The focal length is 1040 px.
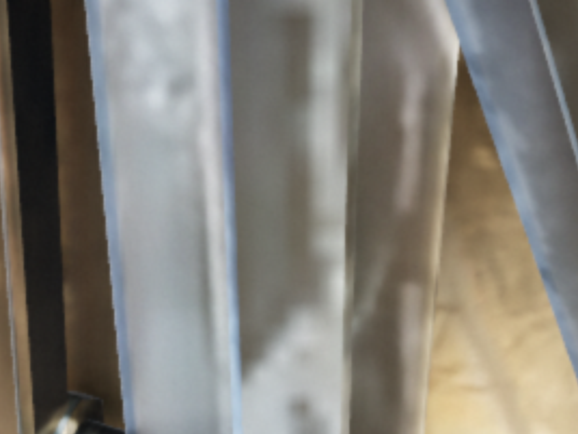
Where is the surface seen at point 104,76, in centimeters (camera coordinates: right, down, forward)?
(-1.7, -1.3, 9.6)

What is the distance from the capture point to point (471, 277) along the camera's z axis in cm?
16.2

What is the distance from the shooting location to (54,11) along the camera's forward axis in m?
0.125

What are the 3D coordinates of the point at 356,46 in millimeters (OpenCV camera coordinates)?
(5, -12, 74)

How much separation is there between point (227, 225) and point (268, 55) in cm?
1.4

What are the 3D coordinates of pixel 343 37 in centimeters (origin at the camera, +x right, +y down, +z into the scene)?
(0.4, -1.3, 7.3)

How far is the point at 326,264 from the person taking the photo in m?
0.082

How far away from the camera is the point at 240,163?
78 mm

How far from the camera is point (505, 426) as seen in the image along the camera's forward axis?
0.179m

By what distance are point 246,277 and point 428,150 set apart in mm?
25

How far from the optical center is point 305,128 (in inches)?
3.01

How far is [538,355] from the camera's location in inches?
6.84

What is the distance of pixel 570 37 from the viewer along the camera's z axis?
7.8 cm

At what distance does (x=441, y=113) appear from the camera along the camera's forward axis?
9.6 cm
